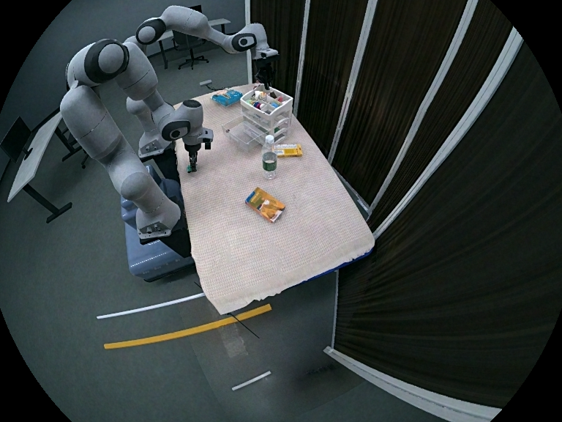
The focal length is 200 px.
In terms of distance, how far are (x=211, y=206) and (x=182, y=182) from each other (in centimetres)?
21.2

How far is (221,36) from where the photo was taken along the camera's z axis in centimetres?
66.8

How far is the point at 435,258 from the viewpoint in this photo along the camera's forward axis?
40.8 centimetres

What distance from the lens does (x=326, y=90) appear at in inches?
50.26

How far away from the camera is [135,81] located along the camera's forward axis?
365mm

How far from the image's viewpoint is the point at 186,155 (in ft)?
3.169

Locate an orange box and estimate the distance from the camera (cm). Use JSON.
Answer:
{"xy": [258, 200], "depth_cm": 82.4}

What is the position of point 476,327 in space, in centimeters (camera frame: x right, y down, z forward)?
(38.9, 23.3, 22.5)

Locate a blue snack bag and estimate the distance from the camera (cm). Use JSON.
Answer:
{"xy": [230, 94], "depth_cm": 116.4}

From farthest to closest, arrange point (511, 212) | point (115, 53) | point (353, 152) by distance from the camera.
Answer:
1. point (353, 152)
2. point (115, 53)
3. point (511, 212)

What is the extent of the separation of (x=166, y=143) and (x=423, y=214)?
3.915ft

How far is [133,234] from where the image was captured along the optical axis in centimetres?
110.8

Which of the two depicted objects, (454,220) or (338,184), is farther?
(338,184)

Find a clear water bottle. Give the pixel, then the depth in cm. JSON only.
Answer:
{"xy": [271, 158], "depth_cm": 77.8}

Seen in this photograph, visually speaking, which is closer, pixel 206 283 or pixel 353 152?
pixel 206 283

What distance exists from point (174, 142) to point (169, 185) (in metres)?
0.256

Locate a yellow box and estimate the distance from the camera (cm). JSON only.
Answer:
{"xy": [291, 149], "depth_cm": 97.2}

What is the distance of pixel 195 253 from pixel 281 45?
1510 millimetres

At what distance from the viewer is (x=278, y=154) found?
95.2 centimetres

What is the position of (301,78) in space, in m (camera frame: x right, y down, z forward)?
(0.166, -1.057, 1.389)

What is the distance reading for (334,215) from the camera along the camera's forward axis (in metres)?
0.840
